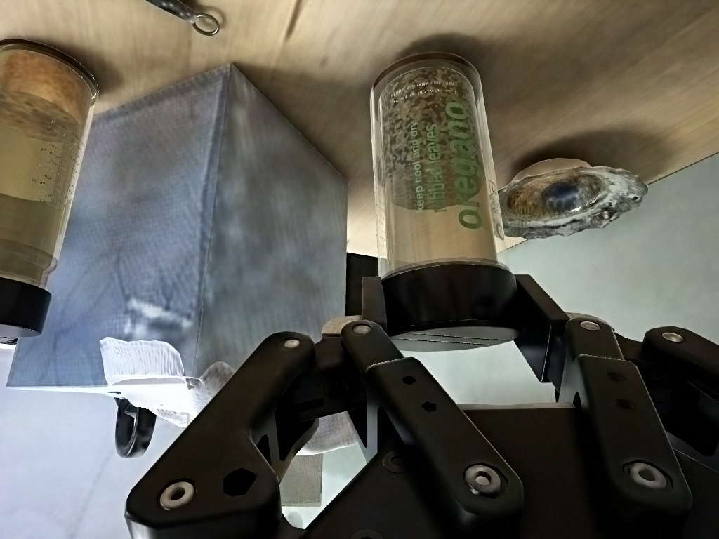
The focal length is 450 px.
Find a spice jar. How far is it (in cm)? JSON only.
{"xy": [414, 222], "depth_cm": 15.0}
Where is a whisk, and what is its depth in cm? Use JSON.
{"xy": [186, 12], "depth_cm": 16.1}
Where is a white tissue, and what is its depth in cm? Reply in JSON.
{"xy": [161, 363], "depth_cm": 15.3}
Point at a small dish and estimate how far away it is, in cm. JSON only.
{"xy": [575, 192], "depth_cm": 28.0}
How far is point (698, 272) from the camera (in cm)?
25.4
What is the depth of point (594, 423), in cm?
8.1
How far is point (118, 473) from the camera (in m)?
1.15
